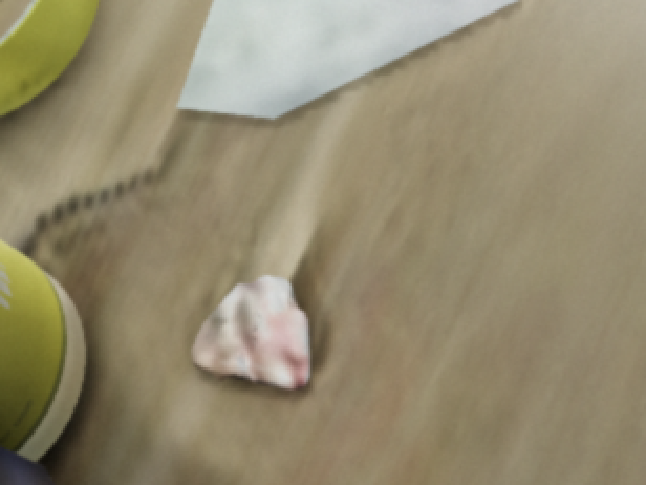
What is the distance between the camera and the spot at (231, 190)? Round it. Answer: 0.39 metres.
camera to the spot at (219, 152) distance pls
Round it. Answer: 0.39 metres.
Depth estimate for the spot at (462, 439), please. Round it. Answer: 0.34 metres.
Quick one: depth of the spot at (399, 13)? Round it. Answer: 0.38 metres.
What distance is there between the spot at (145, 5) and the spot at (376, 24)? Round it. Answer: 0.08 metres.
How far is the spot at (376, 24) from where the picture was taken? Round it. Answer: 0.39 metres.
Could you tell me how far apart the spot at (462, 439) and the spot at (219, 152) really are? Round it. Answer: 0.11 metres.
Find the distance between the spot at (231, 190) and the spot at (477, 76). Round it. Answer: 0.07 metres.
